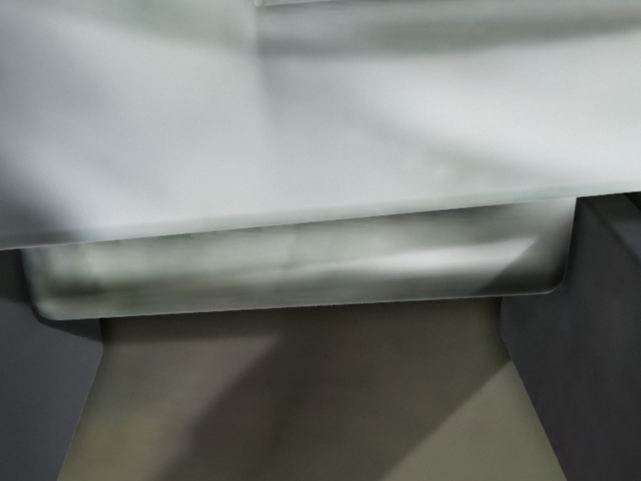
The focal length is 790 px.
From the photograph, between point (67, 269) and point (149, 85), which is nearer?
point (149, 85)

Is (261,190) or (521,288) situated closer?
(261,190)

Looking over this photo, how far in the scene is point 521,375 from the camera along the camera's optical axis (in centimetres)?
7.3

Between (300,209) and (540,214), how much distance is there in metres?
0.024

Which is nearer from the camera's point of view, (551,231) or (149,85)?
(149,85)

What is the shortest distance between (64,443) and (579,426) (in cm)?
4.1

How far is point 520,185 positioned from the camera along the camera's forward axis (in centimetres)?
4.0

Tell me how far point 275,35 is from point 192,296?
2.9cm

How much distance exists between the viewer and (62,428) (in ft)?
0.213

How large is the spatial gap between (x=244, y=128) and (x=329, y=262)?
0.023 metres

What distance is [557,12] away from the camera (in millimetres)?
35

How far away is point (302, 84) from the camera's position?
35 mm

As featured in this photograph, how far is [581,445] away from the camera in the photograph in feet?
0.190

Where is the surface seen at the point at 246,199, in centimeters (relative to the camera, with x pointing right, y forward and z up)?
(-0.3, 3.7, 0.2)

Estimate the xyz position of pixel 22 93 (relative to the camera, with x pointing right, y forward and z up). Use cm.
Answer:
(-1.2, 3.2, 0.6)

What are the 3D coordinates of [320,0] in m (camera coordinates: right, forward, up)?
(0.000, 0.031, 0.010)

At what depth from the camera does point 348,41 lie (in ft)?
0.112

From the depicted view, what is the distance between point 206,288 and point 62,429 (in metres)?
0.019

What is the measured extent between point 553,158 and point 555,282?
0.84 inches

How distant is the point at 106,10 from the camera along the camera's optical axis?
0.031 metres

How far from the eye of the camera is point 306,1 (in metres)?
0.031
